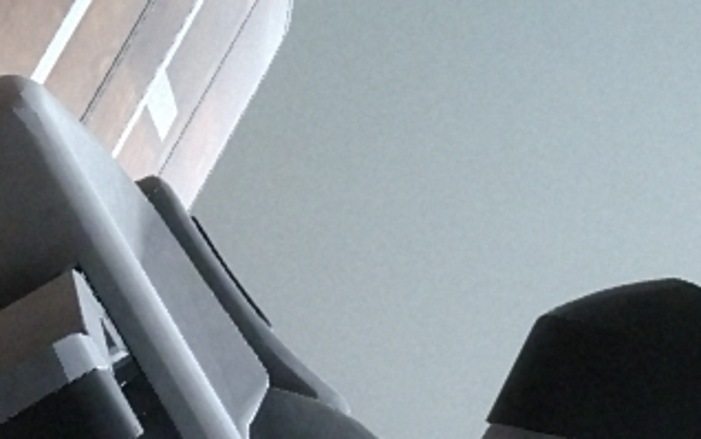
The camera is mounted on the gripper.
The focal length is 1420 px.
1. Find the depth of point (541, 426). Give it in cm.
about 36.3cm
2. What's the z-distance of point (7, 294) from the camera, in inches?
about 8.3in
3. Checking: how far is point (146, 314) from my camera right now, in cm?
about 21.4cm
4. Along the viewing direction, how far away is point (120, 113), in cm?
about 86.6cm
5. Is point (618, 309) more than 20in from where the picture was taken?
nope
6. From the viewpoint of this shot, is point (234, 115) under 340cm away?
yep
